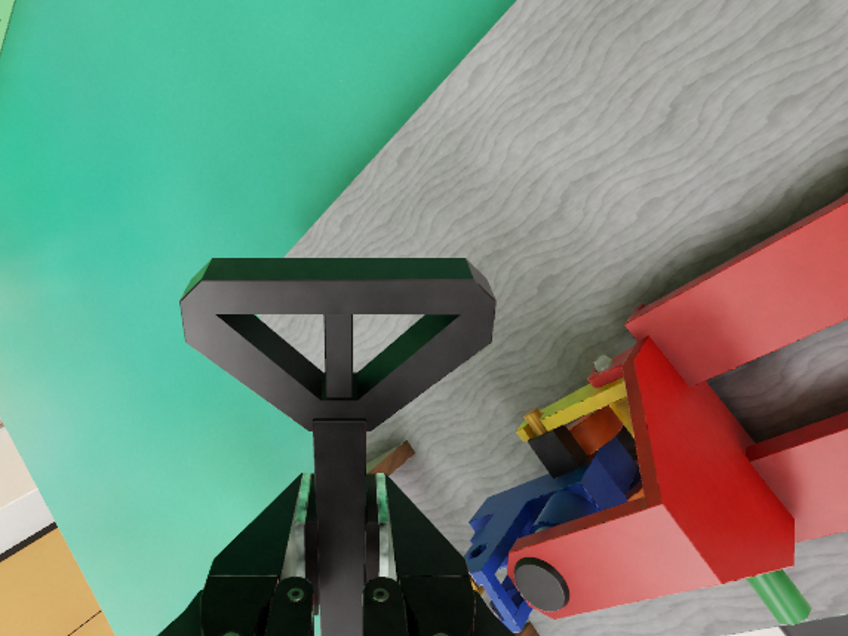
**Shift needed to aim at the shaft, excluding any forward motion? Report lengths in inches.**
right: 6.9 inches / down: 2.9 inches

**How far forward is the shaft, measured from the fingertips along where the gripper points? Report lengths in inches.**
2.4 inches

